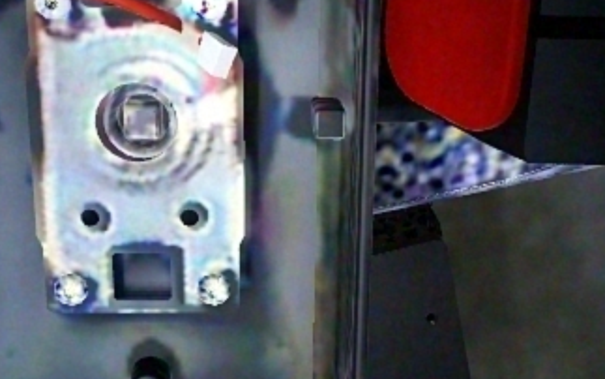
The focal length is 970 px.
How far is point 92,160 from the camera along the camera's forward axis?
0.155 metres

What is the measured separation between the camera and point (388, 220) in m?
0.695

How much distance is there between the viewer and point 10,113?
160 millimetres

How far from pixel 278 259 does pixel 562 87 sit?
0.206 ft

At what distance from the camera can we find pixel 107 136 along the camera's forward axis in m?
0.158

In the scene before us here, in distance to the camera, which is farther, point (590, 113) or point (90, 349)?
point (90, 349)

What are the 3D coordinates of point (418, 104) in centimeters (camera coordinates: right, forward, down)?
(1.8, 15.1, -1.3)

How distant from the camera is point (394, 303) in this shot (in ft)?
2.208

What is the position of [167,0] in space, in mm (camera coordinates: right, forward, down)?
(-21, 152, -30)

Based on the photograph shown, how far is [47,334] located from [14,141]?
36 millimetres

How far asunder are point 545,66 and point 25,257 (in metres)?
0.094

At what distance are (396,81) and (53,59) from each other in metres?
0.054

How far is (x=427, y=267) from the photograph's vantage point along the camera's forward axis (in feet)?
2.180

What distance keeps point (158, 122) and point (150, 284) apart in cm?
3.0

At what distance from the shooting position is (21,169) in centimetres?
16.3

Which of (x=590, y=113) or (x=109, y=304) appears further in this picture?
(x=109, y=304)

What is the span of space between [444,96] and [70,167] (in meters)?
0.061

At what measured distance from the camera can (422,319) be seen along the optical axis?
2.236ft

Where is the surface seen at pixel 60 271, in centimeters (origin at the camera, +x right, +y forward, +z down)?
(-4.0, 16.1, 1.4)

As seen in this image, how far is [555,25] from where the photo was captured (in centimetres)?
13.0
